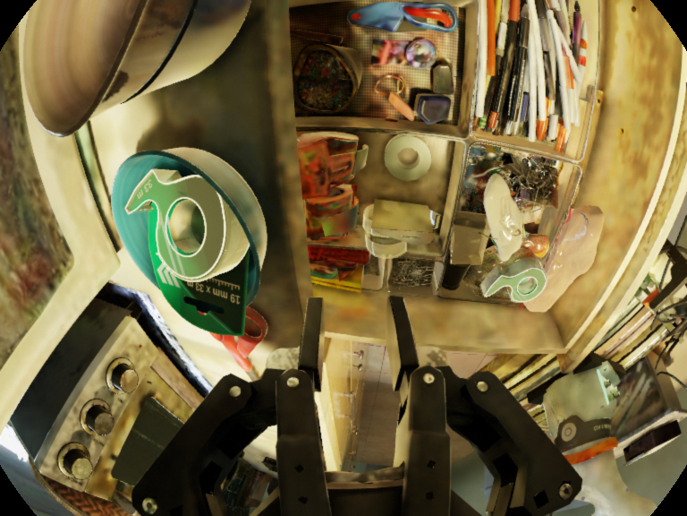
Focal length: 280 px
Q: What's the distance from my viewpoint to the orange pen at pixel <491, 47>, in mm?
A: Somewhere near 188 mm.
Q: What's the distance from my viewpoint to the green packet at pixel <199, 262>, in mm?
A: Somewhere near 134 mm.
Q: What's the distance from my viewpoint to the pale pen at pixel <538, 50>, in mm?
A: Somewhere near 175 mm.
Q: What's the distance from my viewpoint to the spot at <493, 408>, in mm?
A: Somewhere near 69 mm.
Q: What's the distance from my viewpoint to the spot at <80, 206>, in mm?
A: Somewhere near 147 mm.
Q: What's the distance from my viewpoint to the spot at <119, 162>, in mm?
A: Somewhere near 163 mm.
